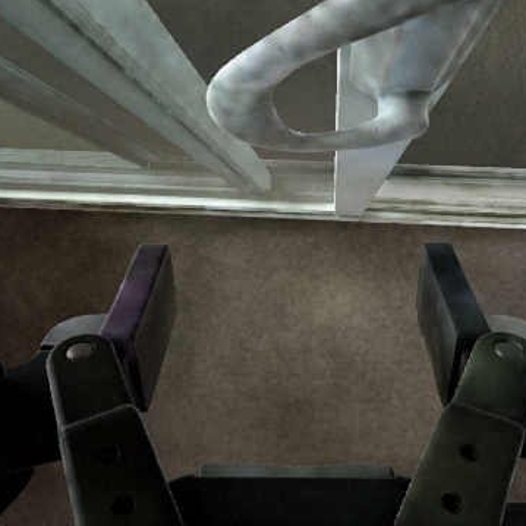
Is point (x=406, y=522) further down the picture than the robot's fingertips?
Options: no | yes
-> yes
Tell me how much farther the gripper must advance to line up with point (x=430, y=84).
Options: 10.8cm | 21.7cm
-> 10.8cm
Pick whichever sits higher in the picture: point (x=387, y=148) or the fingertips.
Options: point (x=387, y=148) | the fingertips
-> point (x=387, y=148)
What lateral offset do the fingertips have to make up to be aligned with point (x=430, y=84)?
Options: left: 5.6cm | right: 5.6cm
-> right: 5.6cm
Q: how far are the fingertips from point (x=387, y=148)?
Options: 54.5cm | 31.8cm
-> 31.8cm
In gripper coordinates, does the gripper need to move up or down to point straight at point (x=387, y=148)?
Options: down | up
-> down
